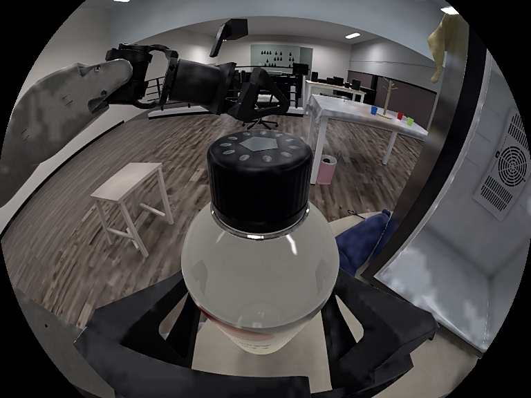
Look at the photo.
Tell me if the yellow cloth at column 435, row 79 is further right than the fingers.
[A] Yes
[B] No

[A] Yes

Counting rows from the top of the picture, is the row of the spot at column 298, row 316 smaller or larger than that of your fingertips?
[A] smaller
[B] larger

[B] larger

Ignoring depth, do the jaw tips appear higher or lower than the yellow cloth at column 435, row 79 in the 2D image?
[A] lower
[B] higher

[A] lower

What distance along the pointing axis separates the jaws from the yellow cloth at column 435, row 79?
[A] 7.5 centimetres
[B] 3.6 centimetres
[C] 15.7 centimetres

[C] 15.7 centimetres

